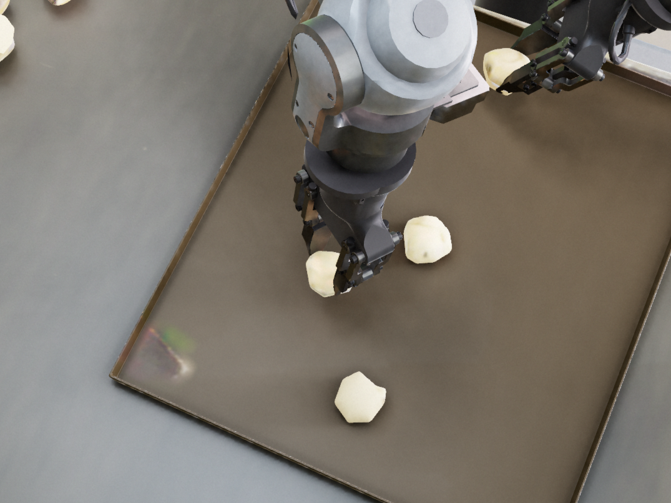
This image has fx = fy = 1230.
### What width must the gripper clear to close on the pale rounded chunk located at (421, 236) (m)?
0.039

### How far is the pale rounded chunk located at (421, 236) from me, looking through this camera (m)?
1.041

